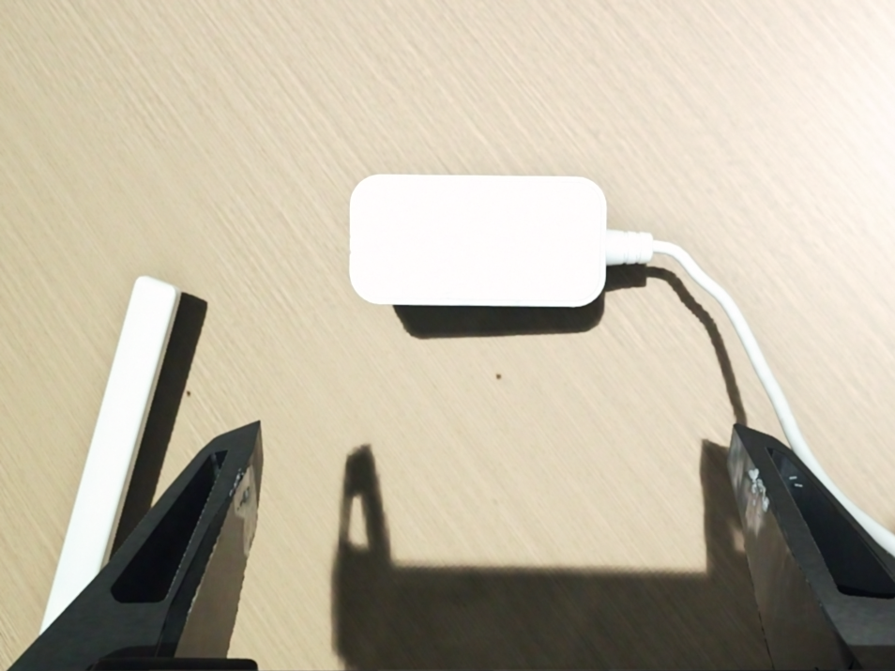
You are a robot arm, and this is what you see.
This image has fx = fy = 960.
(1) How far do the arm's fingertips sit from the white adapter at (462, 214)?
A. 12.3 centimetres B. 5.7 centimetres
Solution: B. 5.7 centimetres
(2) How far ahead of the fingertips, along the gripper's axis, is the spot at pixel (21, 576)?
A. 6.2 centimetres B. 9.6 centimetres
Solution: B. 9.6 centimetres
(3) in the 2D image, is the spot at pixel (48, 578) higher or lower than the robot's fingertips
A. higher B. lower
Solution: B. lower
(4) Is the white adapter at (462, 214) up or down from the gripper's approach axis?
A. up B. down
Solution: A. up
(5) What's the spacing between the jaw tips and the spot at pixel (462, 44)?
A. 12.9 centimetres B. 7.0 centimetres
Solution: A. 12.9 centimetres
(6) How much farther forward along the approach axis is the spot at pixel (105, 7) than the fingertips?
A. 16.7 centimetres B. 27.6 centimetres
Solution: A. 16.7 centimetres
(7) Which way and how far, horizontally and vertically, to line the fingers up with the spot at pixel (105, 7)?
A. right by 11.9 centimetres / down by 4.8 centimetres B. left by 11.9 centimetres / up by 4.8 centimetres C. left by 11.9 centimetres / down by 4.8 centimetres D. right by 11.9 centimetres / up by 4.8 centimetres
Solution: B. left by 11.9 centimetres / up by 4.8 centimetres
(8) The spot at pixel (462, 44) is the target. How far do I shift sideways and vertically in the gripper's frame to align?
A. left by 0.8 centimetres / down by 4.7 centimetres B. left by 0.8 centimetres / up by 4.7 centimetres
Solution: B. left by 0.8 centimetres / up by 4.7 centimetres
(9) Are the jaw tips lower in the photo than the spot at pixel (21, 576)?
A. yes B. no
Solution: B. no
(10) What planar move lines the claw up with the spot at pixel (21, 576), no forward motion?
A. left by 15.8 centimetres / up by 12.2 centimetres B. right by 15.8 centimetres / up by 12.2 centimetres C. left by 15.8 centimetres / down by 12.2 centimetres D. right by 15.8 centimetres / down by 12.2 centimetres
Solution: C. left by 15.8 centimetres / down by 12.2 centimetres
